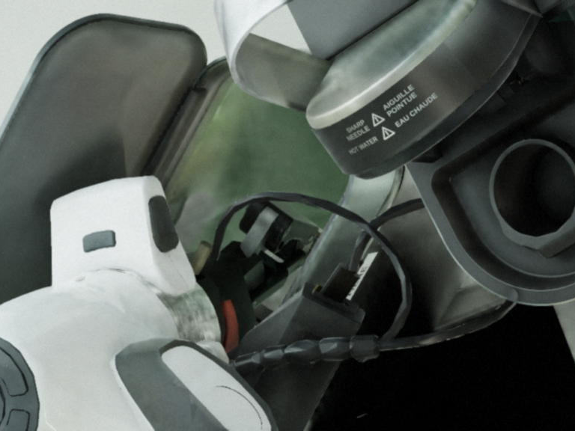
1. Estimate, in the real 3D scene, the distance from the spot at pixel (455, 61) to the spot at pixel (9, 414). Tell me briefly.
That's roughly 0.29 meters.
2. distance from the spot at pixel (94, 84) to the spot at pixel (276, 157)? Tell me briefly.
roughly 0.18 meters
3. Camera distance of the spot at pixel (367, 389)? Tell me briefly.
Around 1.70 meters.
4. Depth reading at the spot at pixel (94, 84)? Tell me briefly.
Approximately 1.49 meters.
5. i need the depth for the spot at pixel (304, 332)
Tell me briefly.
Its depth is about 1.47 meters.
6. Camera-to-spot at pixel (252, 346) range? Tell me briefly.
Roughly 1.48 meters.
7. I'd like the distance from the camera to the spot at pixel (276, 157). Tell me briefly.
1.64 meters.
8. Depth estimate for the spot at pixel (455, 61), please. Tell me briefly.
Approximately 1.25 meters.
